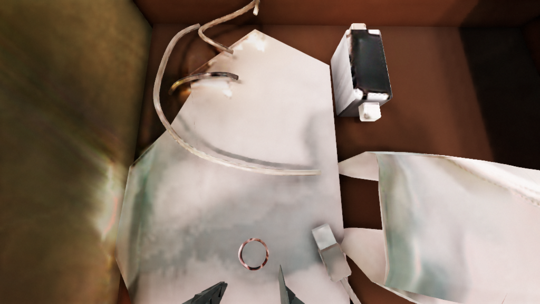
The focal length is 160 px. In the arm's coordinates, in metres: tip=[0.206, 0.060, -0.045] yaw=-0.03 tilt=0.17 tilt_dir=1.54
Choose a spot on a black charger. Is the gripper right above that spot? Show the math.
Black charger: pixel (359, 88)
Where the gripper would land: (255, 256)
Gap right in the picture ≈ 0.072 m
Gap up in the picture ≈ 0.114 m
Picture right, in the arm's axes = (cos(yaw), sin(yaw)) = (cos(-0.03), sin(-0.03)) = (1.000, -0.030)
Picture up, in the arm's axes = (-sin(yaw), cos(yaw)) = (0.030, 1.000)
Move = gap right · picture right + gap up · picture up = 0.072 · (1.000, -0.030) + 0.114 · (0.030, 1.000) = (0.075, 0.112) m
New position = tip + move = (0.206, 0.060) + (0.075, 0.112) = (0.281, 0.172) m
Distance to move = √(0.075² + 0.112²) = 0.135 m
Lined up (within 0.02 m)? 0.135 ≥ 0.02, so no
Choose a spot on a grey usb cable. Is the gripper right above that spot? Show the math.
Grey usb cable: pixel (334, 272)
Where the gripper would land: (255, 256)
Gap right in the picture ≈ 0.050 m
Gap up in the picture ≈ -0.005 m
Picture right, in the arm's axes = (cos(yaw), sin(yaw)) = (cos(-0.03), sin(-0.03)) = (1.000, -0.030)
Picture up, in the arm's axes = (-sin(yaw), cos(yaw)) = (0.030, 1.000)
Move = gap right · picture right + gap up · picture up = 0.050 · (1.000, -0.030) + (-0.005) · (0.030, 1.000) = (0.050, -0.007) m
New position = tip + move = (0.206, 0.060) + (0.050, -0.007) = (0.256, 0.053) m
Distance to move = √(0.050² + (-0.007)²) = 0.050 m
Lined up (within 0.02 m)? 0.050 ≥ 0.02, so no
